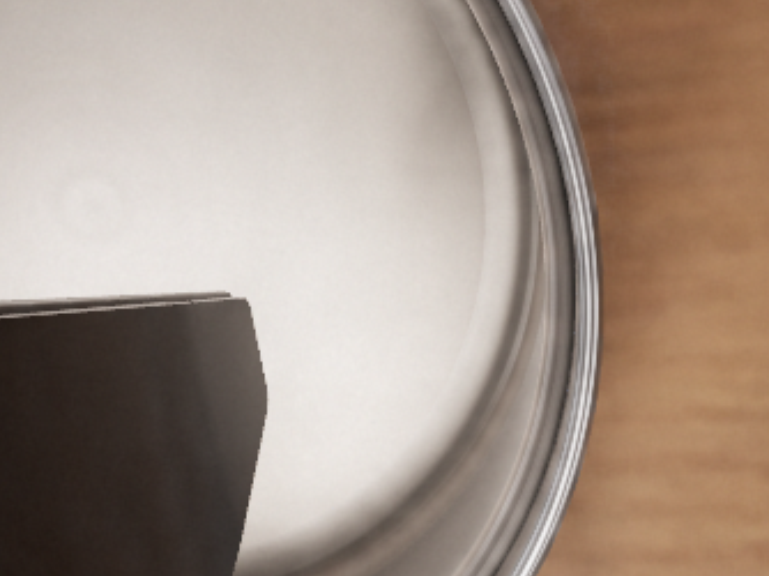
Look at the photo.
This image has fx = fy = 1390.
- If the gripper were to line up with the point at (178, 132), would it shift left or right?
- Left
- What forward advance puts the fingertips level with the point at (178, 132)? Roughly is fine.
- About 3 cm
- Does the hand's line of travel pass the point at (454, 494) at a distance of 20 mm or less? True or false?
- False
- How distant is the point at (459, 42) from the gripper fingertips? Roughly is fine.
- About 3 cm
